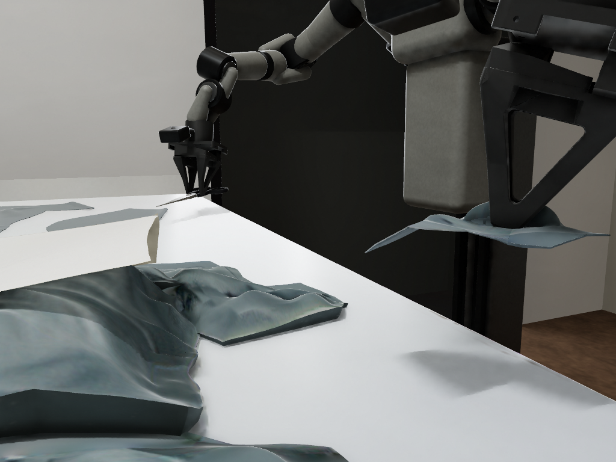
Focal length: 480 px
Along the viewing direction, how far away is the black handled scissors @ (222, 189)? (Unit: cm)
It's 99.7 centimetres away.
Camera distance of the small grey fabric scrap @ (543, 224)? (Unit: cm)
Around 24.7 centimetres.
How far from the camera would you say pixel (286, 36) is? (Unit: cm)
That's 116.6 centimetres.
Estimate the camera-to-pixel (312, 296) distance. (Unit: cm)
Roughly 37.6 centimetres.
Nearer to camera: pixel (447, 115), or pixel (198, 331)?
Pixel (198, 331) is closest.
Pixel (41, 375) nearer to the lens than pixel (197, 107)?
yes
